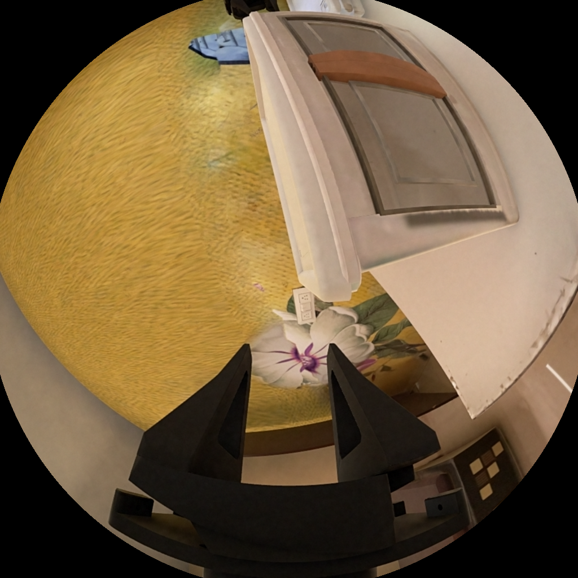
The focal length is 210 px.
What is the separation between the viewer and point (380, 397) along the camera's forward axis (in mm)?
62

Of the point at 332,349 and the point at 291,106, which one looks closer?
the point at 332,349

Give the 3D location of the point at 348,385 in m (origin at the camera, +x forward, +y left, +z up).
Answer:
(0.073, -0.023, -0.038)

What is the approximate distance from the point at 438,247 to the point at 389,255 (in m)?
0.056

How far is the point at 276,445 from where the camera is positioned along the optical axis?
1.146 m

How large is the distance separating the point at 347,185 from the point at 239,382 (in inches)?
5.43

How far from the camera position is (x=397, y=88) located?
0.401ft

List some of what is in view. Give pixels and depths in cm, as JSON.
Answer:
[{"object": "lidded container", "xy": [318, 255], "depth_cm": 13.9}, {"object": "white plastic storage container", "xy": [482, 227], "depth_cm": 13.7}]

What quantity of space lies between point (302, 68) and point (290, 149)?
10.8cm

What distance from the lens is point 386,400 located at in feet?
0.197

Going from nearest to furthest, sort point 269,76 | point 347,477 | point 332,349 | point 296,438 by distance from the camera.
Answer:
1. point 347,477
2. point 332,349
3. point 269,76
4. point 296,438

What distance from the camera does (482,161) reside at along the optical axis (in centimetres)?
12.7

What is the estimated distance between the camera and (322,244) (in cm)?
13.7

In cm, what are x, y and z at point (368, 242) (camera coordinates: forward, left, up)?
(13.4, -5.5, 3.2)

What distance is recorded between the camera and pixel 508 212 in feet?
0.436

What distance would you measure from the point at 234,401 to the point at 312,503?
0.238 feet

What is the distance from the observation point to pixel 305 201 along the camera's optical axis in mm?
136

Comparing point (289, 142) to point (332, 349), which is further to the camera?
point (289, 142)
